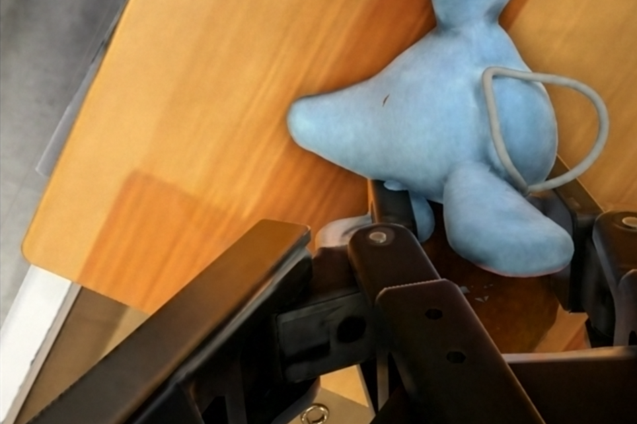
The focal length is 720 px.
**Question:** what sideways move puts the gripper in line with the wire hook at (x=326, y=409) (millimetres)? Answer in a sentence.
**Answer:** The horizontal offset in the image from the tool tip to the wire hook at (x=326, y=409) is 32 mm left.

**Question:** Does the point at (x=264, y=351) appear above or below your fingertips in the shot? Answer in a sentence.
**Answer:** In the shot, the point at (x=264, y=351) is below the fingertips.

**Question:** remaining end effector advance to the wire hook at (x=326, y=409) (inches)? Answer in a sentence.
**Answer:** The along-axis distance from the fingertips to the wire hook at (x=326, y=409) works out to 4.0 in.

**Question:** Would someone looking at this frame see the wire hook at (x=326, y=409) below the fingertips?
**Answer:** Yes.

